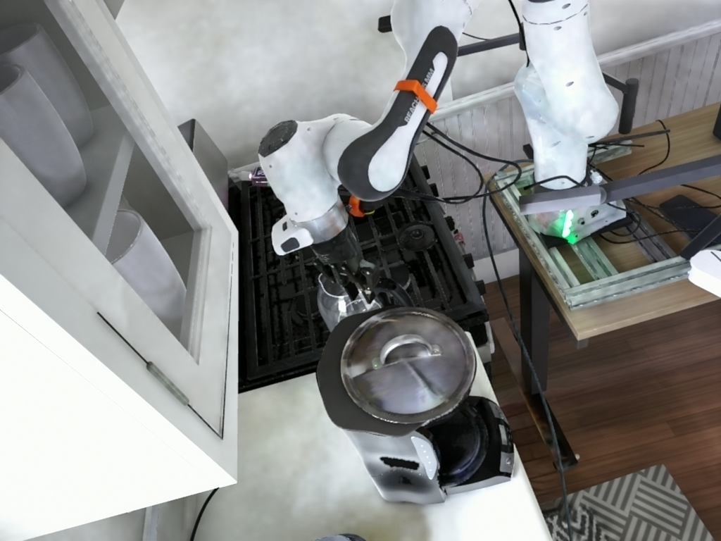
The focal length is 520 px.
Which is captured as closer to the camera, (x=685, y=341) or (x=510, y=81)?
(x=510, y=81)

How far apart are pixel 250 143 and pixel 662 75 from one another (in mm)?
1408

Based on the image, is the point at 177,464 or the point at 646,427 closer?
the point at 177,464

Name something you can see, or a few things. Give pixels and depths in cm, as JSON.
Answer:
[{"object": "coffee maker", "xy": [417, 472], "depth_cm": 83.3}, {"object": "pot lid", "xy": [389, 382], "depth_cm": 71.0}, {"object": "stove", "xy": [258, 370], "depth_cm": 113.6}, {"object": "cabinet", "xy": [80, 129], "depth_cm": 41.5}]

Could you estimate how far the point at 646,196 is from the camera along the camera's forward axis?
4.335ft

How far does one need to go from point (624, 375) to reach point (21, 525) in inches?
75.65

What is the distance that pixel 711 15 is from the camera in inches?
63.46

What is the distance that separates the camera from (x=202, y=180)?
26.31 inches

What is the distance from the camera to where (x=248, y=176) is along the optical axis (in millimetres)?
1571

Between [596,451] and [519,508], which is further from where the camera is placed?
[596,451]

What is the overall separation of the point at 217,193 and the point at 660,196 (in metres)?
1.151

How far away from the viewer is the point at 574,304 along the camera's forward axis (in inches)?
44.38

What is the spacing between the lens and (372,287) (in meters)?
0.894

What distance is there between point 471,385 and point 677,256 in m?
0.721

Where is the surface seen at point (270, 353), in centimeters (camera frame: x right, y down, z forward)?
(-20.3, 18.7, 115.9)

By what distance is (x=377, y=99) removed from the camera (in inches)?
63.98

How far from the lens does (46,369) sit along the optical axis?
1.117 ft

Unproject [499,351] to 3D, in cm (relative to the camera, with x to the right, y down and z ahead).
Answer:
(56.3, 32.9, 209.1)
